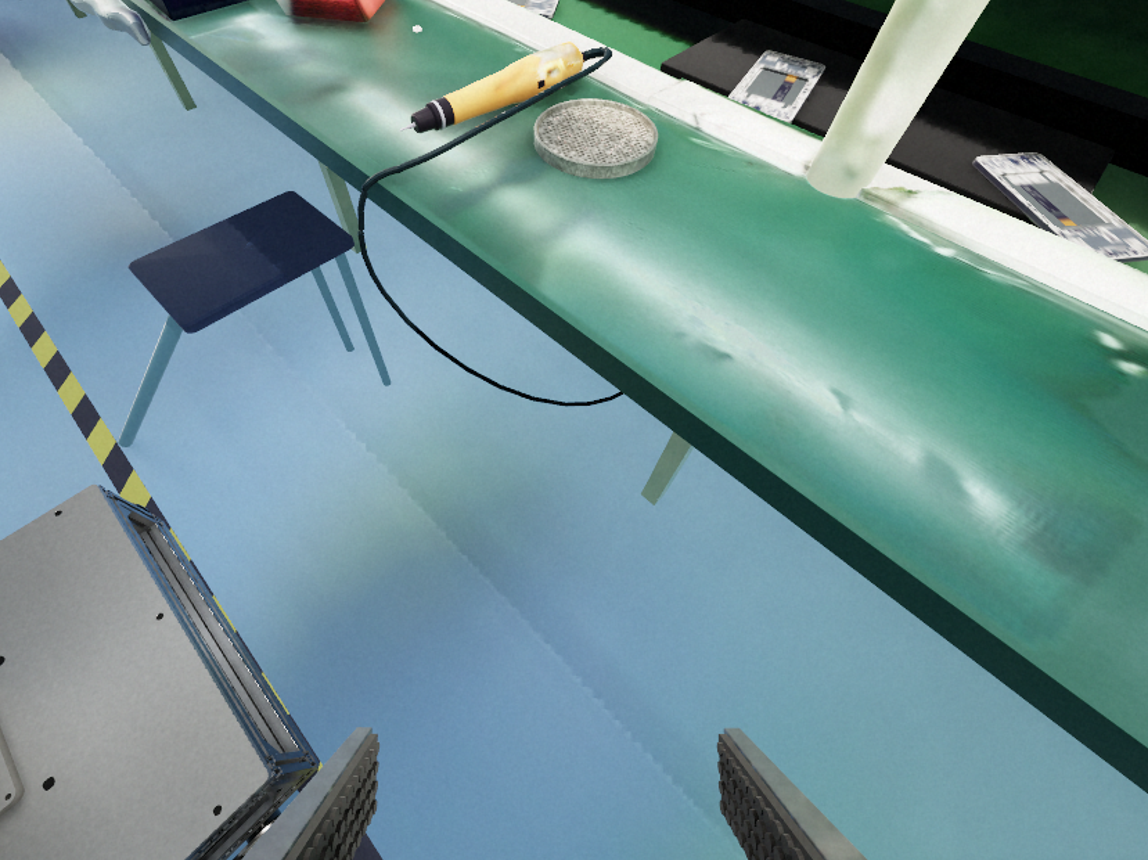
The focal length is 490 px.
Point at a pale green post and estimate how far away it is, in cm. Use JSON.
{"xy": [846, 147], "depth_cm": 42.4}
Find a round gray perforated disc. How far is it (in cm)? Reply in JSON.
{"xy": [589, 165], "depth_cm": 45.0}
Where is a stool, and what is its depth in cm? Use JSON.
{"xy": [287, 251], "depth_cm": 88.6}
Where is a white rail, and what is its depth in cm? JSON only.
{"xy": [1129, 299], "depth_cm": 37.9}
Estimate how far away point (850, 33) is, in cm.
66.2
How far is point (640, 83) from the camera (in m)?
0.55
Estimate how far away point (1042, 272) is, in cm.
39.6
